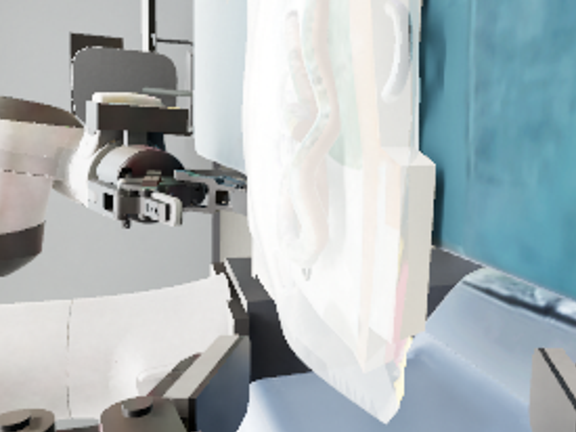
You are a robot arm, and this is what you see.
The clear bag at (313,108) vs point (63,376): is the first one nearer the camera?
A: Yes
B: No
Answer: A
What's the distance to point (218,365) from the camera position?
A: 17 mm
B: 66 mm
C: 131 mm
D: 33 mm
Answer: C
What's the depth of point (453,82) in this frame?
A: 364 mm
B: 249 mm
C: 170 mm
D: 532 mm
Answer: C
